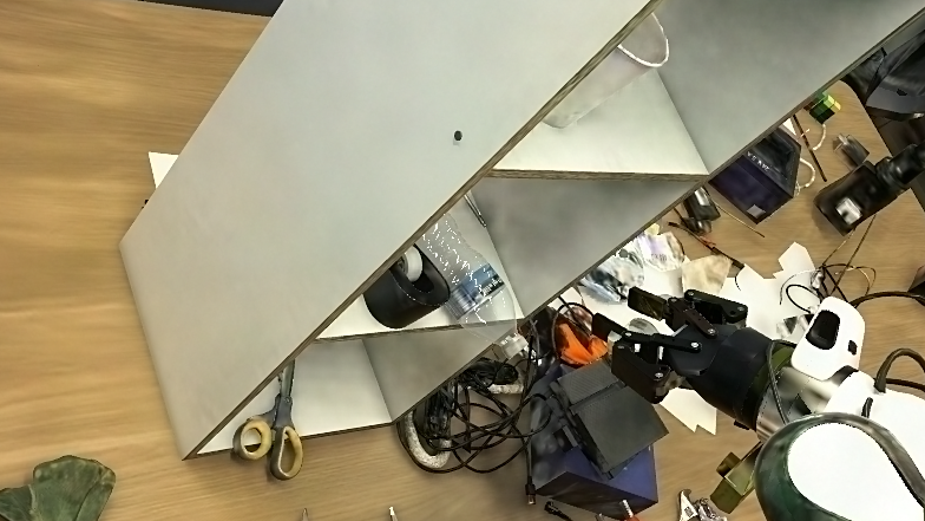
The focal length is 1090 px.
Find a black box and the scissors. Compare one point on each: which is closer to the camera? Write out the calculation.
Black box: at (625, 414), depth ~ 158.4 cm
Scissors: at (281, 417), depth ~ 135.3 cm
Depths: 135.3 < 158.4
Closer to the camera: scissors
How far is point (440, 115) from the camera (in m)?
0.893
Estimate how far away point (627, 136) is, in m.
1.006
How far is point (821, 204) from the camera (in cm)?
248.9
